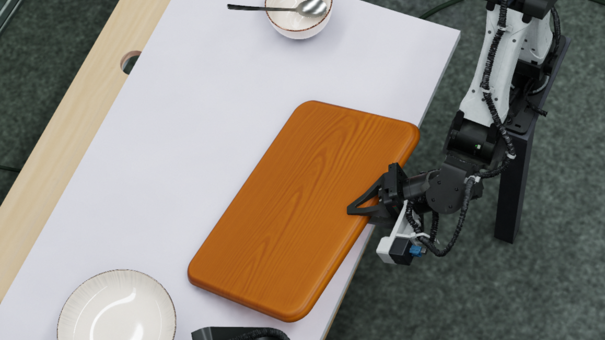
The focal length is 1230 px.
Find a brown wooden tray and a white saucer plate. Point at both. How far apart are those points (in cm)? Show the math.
Brown wooden tray: pixel (316, 164), depth ≈ 195.1 cm
White saucer plate: pixel (103, 330), depth ≈ 184.1 cm
Offset in the image plane ≈ 40.6 cm
Depth offset = 195.1 − 184.1 = 11.0 cm
Straight-line distance = √(offset in the image plane² + depth offset²) = √(40.6² + 11.0²) = 42.1 cm
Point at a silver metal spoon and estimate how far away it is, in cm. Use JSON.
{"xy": [318, 9], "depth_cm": 211.9}
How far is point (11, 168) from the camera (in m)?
2.797
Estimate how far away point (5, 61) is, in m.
2.930
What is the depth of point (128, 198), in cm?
202.5
